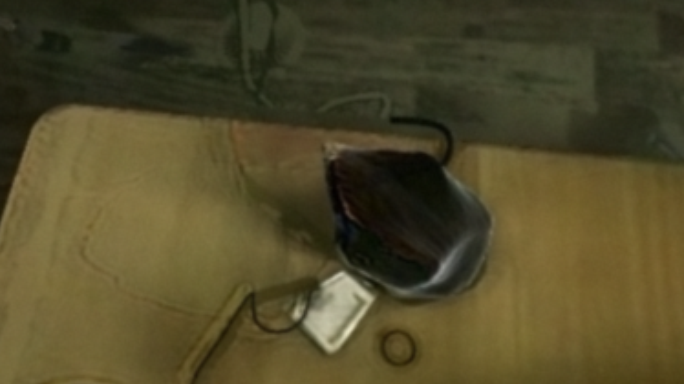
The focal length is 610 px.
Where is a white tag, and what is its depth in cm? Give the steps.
Pixel: (348, 293)
Edges: (312, 337), (355, 276)
Span in the image = sqrt((355 - 312)**2 + (337 - 276)**2) = 75 px
True span ~ 6.6 cm
Depth = focal length * true span / span in the image = 610 * 6.6 / 75 = 53.7 cm
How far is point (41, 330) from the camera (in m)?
0.59
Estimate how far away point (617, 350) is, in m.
0.51
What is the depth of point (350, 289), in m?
0.56
